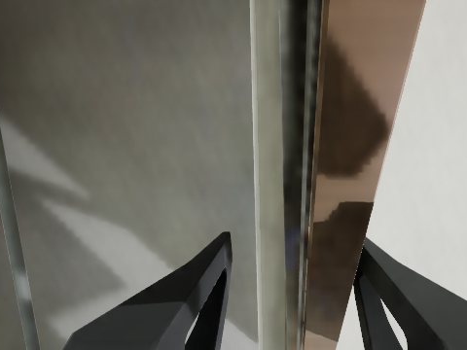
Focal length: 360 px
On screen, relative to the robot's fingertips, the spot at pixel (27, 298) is lower.
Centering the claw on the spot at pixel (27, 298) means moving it 32 centimetres to the left and 25 centimetres down.
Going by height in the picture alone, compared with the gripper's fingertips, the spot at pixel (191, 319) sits lower.
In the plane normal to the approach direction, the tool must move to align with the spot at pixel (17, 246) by 32 centimetres to the left and 18 centimetres down.
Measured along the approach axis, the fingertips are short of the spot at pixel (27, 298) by 19 centimetres.
